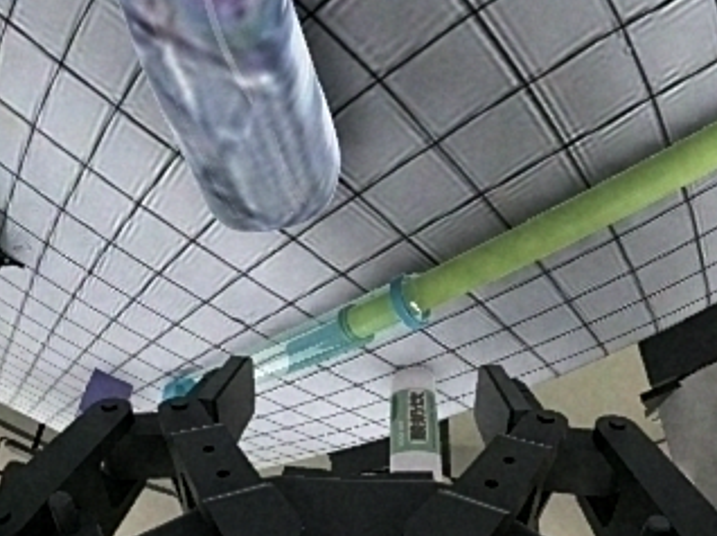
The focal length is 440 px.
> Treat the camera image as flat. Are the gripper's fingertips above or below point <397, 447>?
In the camera image, the gripper's fingertips are above point <397, 447>.
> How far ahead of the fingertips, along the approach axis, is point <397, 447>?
Still 0.133 m.
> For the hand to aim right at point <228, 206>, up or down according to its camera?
Camera frame says up.
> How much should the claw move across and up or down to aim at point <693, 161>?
Approximately 0.150 m right and 0.086 m up.
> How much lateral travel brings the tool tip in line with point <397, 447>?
Looks like 0.019 m right.
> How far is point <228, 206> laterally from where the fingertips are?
About 0.050 m left, I think.
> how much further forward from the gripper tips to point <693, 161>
Roughly 0.027 m ahead of the tips.
